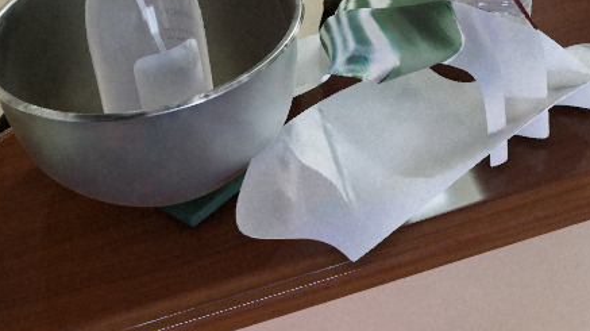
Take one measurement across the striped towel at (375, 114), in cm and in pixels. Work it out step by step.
Real size: about 31.1 cm
Edge pixels: (183, 221), (535, 26)
Size in pixels = sqrt((535 - 183)^2 + (221 - 26)^2) = 402 px
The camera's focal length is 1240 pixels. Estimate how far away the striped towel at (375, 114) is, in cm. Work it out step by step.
Depth = focal length * real size / size in pixels = 1240 * 31.1 / 402 = 95.9 cm
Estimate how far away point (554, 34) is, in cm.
112.0
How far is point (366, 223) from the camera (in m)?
0.913
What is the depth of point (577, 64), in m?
1.008
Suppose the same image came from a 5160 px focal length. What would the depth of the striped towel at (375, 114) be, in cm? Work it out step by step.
Depth = focal length * real size / size in pixels = 5160 * 31.1 / 402 = 399.2 cm
